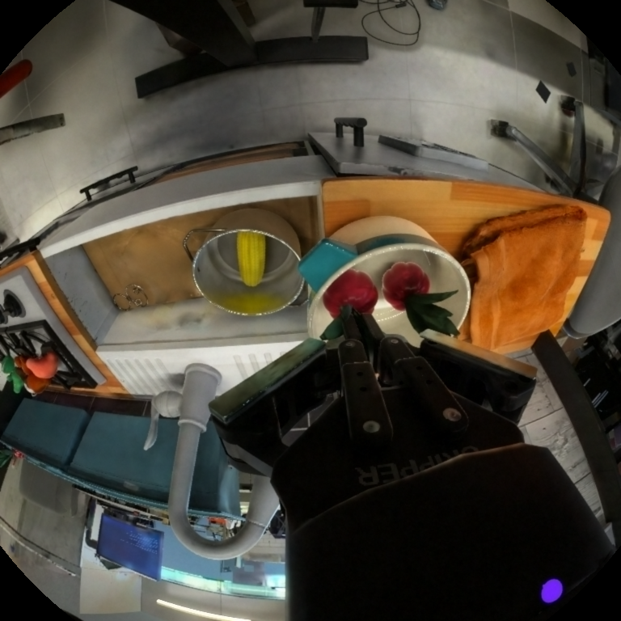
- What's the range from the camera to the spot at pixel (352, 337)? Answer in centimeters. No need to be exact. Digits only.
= 13
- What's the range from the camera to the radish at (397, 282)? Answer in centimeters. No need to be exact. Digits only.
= 20
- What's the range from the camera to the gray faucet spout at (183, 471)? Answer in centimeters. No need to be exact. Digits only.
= 21
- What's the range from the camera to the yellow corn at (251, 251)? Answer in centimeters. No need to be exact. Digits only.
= 28
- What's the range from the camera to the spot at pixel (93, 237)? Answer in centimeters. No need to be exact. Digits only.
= 20
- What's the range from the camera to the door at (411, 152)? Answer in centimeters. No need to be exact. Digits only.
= 27
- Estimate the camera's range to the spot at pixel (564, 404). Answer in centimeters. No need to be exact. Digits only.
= 25
